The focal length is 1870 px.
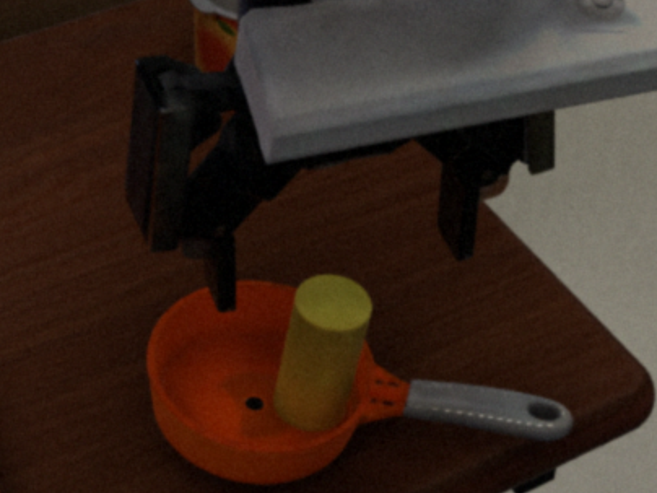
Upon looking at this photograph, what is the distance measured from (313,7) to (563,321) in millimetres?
311

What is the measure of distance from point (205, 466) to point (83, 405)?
0.07 m

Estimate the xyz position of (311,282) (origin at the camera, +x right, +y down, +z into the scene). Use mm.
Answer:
(-6, 14, 715)

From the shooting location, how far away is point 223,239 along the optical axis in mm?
646

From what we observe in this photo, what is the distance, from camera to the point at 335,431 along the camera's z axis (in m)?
0.71

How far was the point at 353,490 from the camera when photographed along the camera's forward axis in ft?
2.38

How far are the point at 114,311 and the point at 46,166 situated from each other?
0.10 metres

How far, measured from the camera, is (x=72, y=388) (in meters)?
0.76

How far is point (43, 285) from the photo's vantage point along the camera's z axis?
80.1cm

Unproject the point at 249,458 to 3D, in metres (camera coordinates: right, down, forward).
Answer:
(-0.029, 0.079, 0.702)

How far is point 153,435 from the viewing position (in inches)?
29.21

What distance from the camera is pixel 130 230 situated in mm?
828

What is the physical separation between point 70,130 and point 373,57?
15.18 inches

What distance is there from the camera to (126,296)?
0.80 meters
